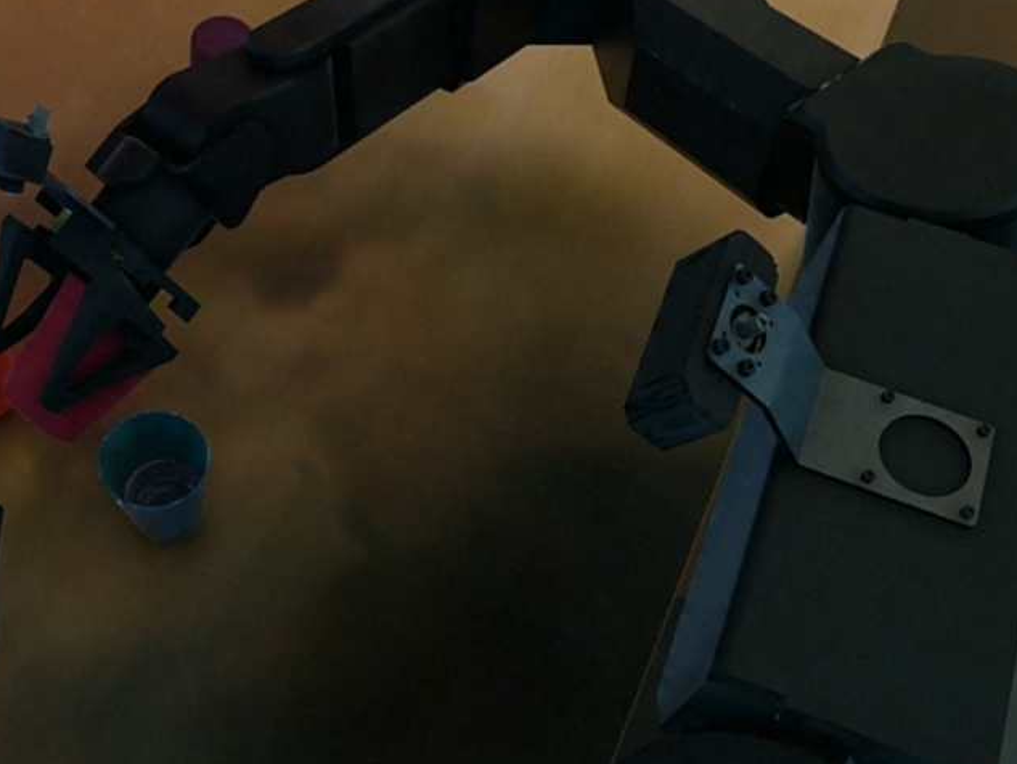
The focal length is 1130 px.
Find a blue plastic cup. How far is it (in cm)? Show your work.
Position in the image: (164, 447)
Opposite edges: (153, 411), (153, 538)
Apparent span = 538 - 411 = 127 px
Physical span: about 9.4 cm
Depth = focal length * physical span / apparent span = 1130 * 9.4 / 127 = 83.6 cm
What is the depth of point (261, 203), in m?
0.980
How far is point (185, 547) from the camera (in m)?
0.841
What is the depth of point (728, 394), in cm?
44.9
